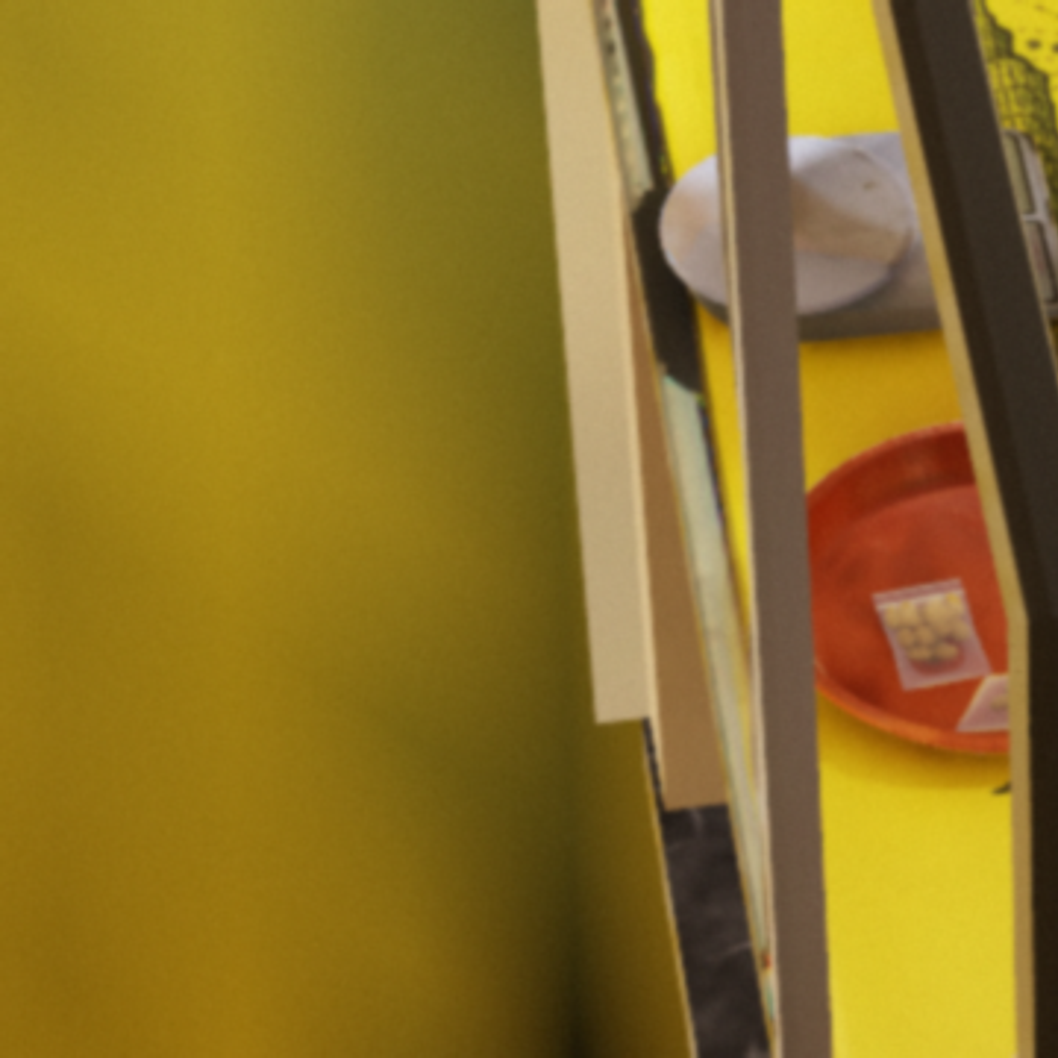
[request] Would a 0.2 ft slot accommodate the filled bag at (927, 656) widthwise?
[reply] yes
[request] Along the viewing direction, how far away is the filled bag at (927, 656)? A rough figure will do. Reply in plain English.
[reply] The camera is 12 ft from the filled bag at (927, 656).
